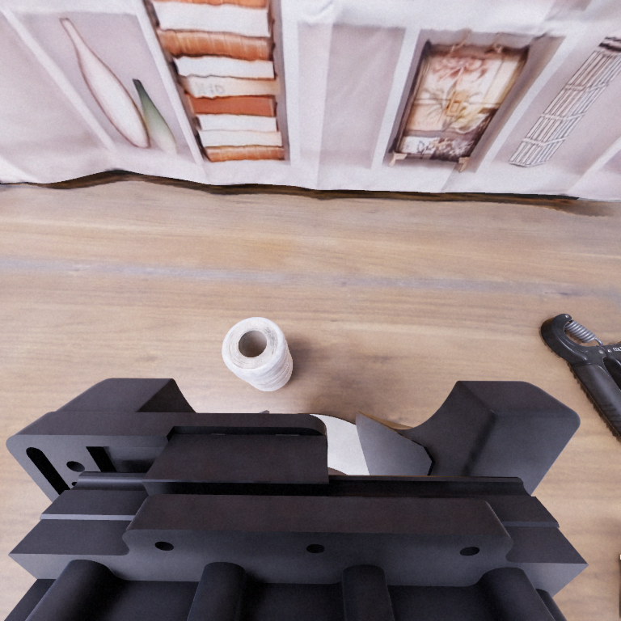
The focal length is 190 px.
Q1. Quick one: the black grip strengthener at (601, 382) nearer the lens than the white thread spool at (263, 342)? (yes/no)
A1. no

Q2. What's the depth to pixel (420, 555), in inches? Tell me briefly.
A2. The distance between the lens and pixel (420, 555) is 1.0 inches.

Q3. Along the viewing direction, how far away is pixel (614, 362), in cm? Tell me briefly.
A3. The z-distance from the camera to pixel (614, 362) is 23.3 centimetres.

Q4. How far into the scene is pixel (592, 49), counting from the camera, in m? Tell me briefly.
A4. Seen from the camera, pixel (592, 49) lies at a depth of 0.239 metres.

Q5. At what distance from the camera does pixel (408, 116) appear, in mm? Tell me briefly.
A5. The depth of pixel (408, 116) is 297 millimetres.

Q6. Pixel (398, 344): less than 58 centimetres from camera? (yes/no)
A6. yes

